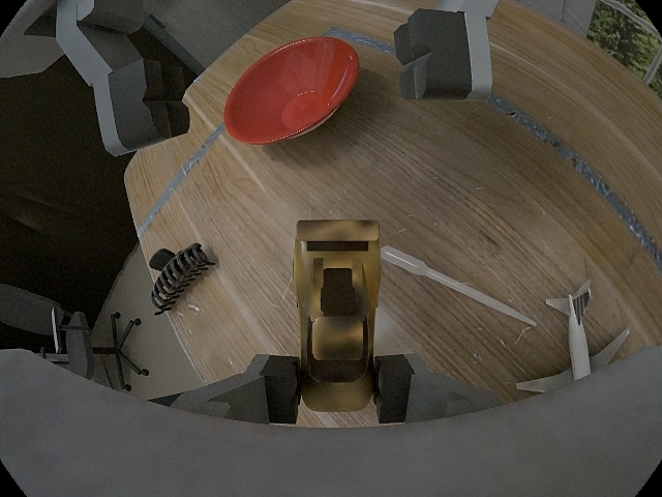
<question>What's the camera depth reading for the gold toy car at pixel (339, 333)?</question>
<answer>6.8 cm</answer>
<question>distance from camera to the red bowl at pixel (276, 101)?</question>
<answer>30.4 cm</answer>
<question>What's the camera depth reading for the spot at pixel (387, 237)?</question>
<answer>23.7 cm</answer>
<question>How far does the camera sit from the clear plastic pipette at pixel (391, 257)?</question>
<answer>22.0 cm</answer>
